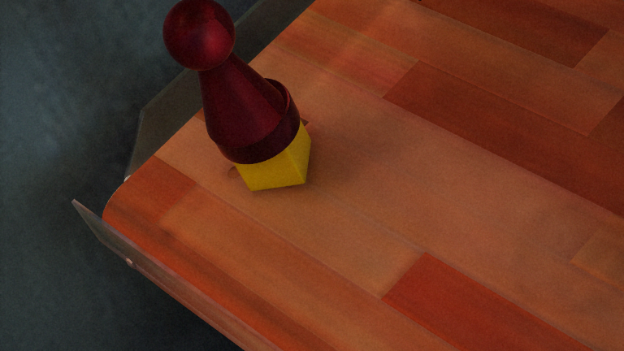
**Question:** Give the depth of the spot at (x=485, y=279) relative to the camera.
**Answer:** 22 in

**Question:** Now find how far the spot at (x=50, y=210) is from the spot at (x=501, y=110).
**Answer:** 11 in

**Question:** Quick one: depth of the spot at (x=270, y=328)?
**Answer:** 23 in

**Question:** Estimate depth: the spot at (x=210, y=125).
**Answer:** 24 in

**Question:** Quick one: depth of the spot at (x=278, y=114)?
**Answer:** 24 in

